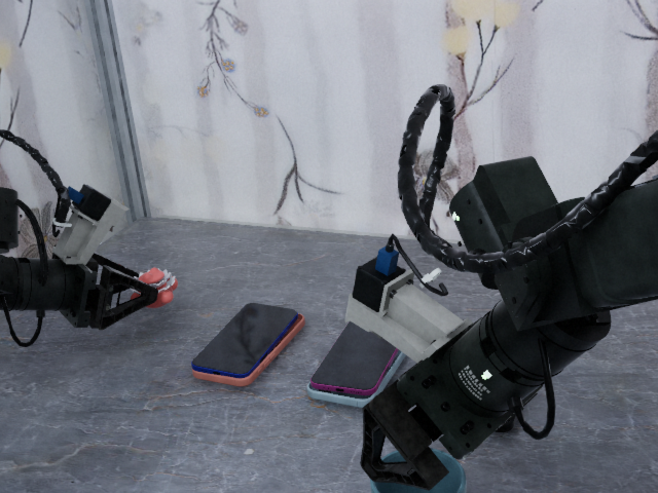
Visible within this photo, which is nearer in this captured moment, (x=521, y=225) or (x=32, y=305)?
(x=521, y=225)

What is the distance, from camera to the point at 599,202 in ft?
1.31

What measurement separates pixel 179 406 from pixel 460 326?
0.41 metres

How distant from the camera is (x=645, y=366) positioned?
890mm

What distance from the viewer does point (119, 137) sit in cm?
138.3

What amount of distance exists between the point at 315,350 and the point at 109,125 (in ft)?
1.99

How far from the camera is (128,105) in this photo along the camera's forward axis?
136.5cm

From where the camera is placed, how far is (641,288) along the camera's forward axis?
0.39 metres

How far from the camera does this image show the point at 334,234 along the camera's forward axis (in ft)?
4.17

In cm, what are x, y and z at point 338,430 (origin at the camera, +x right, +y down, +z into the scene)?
(0.9, 18.0, 83.4)

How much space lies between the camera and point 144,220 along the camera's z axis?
1.39 m

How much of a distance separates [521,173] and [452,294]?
54.0 cm

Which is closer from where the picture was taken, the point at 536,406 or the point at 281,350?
the point at 536,406

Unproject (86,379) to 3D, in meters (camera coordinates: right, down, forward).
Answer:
(-0.272, 0.150, 0.960)

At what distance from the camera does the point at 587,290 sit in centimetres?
42.3

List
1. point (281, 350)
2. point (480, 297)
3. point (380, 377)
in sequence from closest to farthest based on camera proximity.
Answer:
point (380, 377)
point (281, 350)
point (480, 297)

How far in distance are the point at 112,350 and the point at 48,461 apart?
0.20m
